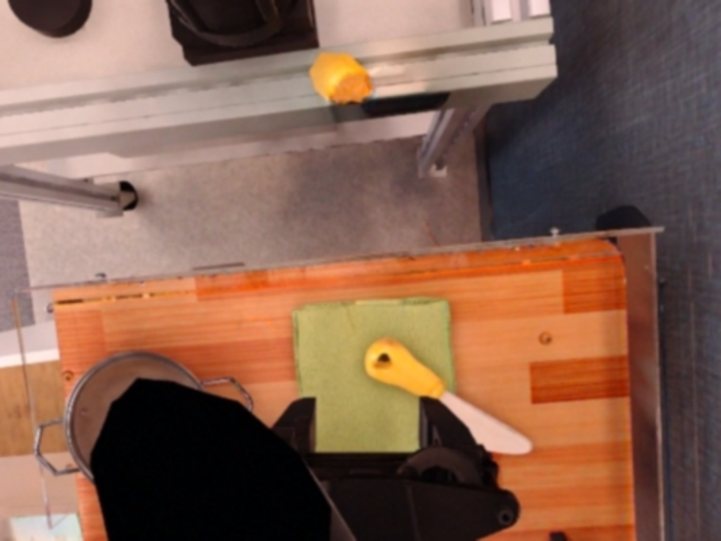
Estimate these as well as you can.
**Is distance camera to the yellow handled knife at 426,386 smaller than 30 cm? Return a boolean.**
true

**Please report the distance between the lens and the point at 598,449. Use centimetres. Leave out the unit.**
26.3

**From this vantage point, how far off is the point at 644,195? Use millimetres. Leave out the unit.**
319

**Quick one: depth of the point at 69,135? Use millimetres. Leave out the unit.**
276

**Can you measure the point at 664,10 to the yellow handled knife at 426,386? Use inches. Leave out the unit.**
12.7

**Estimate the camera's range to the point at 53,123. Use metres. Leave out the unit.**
0.276

